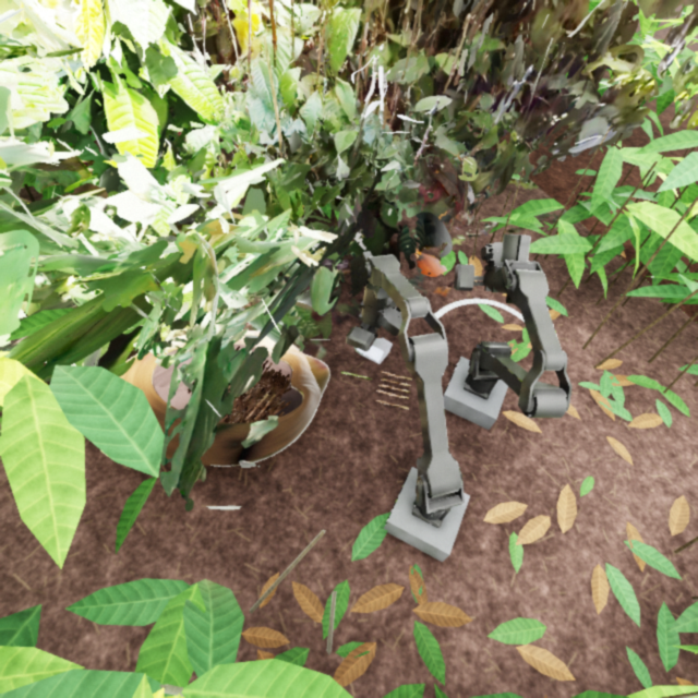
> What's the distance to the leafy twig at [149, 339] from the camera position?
82.6 cm.
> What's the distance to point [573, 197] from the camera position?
194.7 cm.
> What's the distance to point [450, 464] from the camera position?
95.1 cm.
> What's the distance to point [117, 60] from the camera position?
79.9 cm.
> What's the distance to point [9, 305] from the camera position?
60.9 cm.
